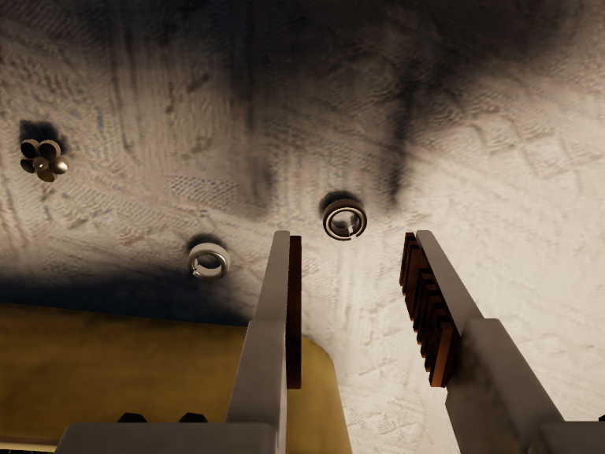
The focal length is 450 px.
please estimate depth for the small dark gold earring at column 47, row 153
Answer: ~4.7 in
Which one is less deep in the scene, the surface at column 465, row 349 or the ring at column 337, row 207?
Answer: The surface at column 465, row 349
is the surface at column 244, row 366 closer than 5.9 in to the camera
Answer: Yes
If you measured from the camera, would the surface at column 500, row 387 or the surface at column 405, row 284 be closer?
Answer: The surface at column 500, row 387
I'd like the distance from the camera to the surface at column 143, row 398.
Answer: ~5.1 in
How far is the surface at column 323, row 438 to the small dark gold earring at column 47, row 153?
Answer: ~4.3 in
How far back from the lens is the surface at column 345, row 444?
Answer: ~5.5 in
